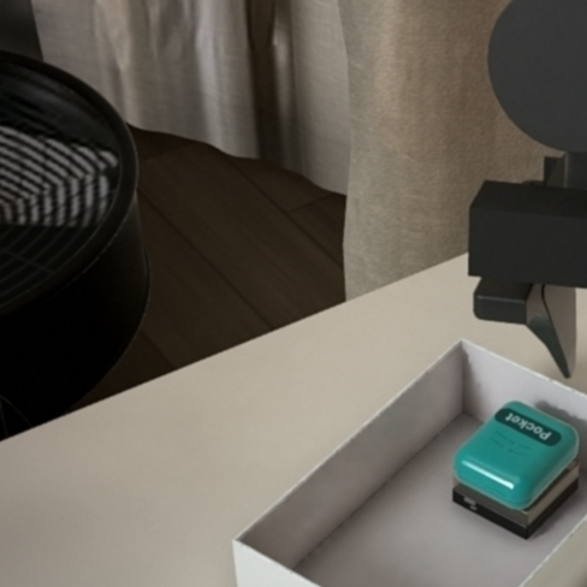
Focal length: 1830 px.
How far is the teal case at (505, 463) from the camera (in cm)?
87.1
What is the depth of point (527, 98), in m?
0.591
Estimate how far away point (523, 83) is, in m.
0.589
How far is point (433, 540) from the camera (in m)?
0.830
